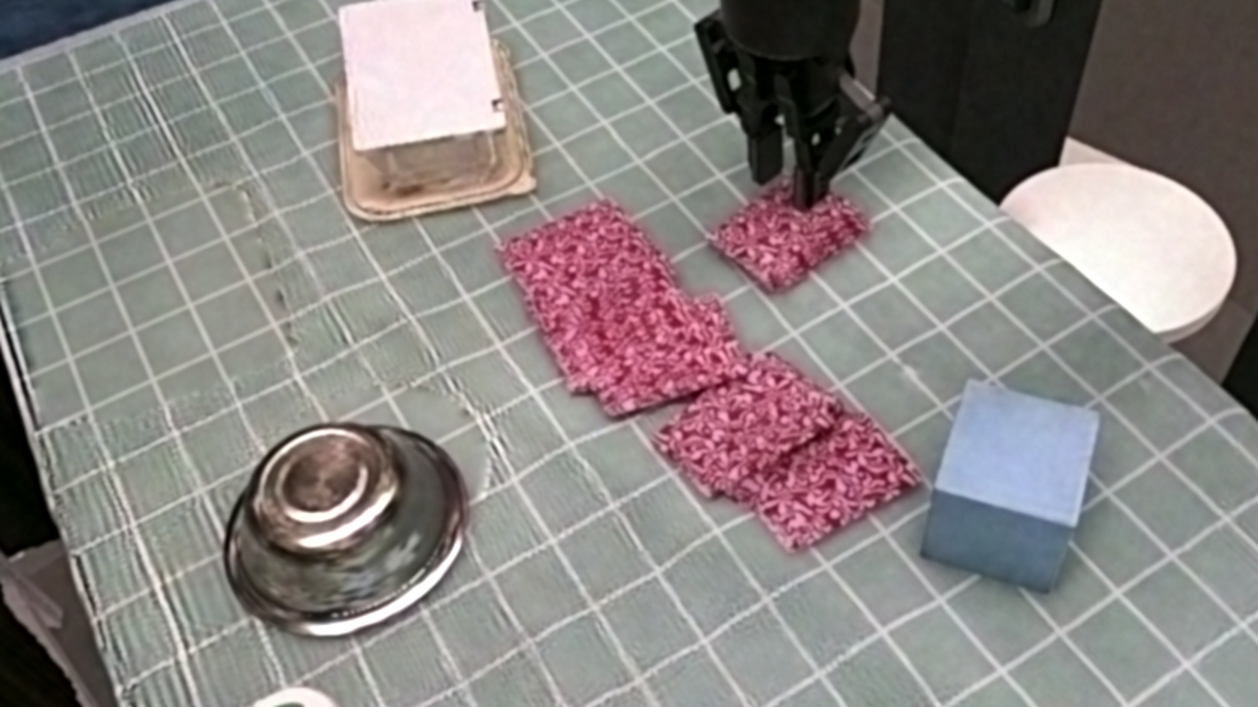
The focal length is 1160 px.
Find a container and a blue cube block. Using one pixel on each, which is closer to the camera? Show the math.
Container: at (433, 109), depth ~ 76.2 cm
Blue cube block: at (1011, 519), depth ~ 55.6 cm
Compare the depths: 55.6 < 76.2
Answer: blue cube block
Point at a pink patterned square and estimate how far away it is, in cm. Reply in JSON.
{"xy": [870, 463], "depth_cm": 64.6}
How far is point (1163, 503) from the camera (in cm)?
62.4
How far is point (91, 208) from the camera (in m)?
0.809
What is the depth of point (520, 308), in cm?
73.5
